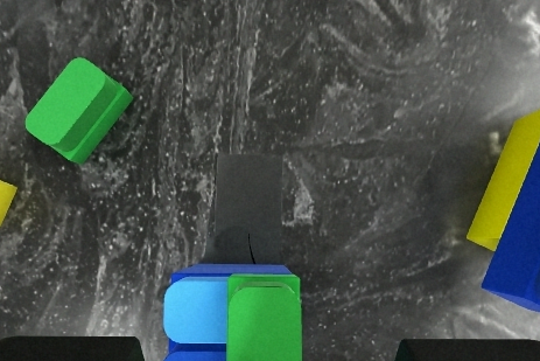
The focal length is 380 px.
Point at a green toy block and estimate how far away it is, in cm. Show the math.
Location: (264, 327)
Endpoints: (226, 342), (301, 342)
Span in the image = 301 − 226 = 75 px
Real span ≈ 2.8 cm
Distance = focal length × real span / span in the image = 380 × 2.8 / 75 = 14.2 cm
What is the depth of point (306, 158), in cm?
27.5
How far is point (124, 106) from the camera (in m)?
0.277
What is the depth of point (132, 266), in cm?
27.0
